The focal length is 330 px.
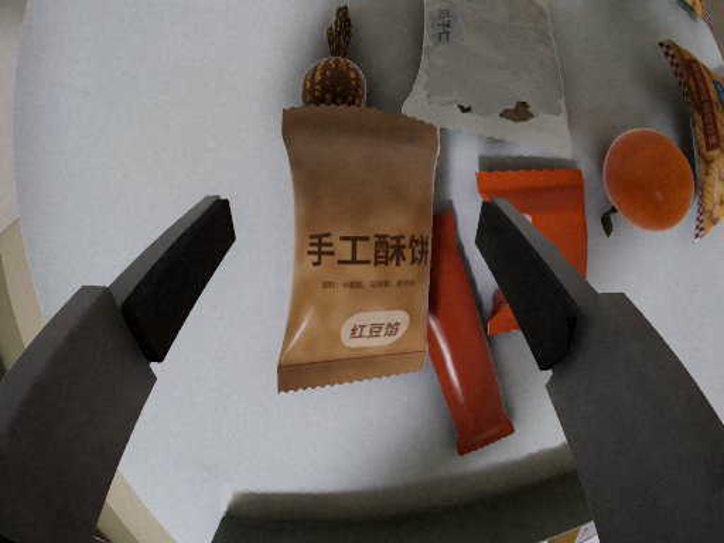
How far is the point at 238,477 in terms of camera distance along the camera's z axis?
149 millimetres

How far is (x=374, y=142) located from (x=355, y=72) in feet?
0.11

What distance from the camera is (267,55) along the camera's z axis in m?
0.12

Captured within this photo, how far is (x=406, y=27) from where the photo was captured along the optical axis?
11.5cm

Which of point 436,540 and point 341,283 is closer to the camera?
point 341,283

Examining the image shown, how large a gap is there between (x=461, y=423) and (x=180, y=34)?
228 millimetres

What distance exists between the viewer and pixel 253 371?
5.44 inches

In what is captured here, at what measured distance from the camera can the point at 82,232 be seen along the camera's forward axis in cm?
12.8

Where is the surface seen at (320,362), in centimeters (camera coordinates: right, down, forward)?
(-1.2, 2.6, 9.2)

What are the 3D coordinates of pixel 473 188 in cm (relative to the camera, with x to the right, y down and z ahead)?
(4.5, -3.4, 12.6)

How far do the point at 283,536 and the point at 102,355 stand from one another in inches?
6.86

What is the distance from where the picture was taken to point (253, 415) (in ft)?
0.47

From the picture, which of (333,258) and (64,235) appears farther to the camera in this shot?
(64,235)

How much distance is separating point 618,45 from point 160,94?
0.24m

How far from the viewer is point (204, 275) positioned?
6.6cm

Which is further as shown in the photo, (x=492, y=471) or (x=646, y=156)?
(x=492, y=471)

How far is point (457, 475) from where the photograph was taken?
14.8cm
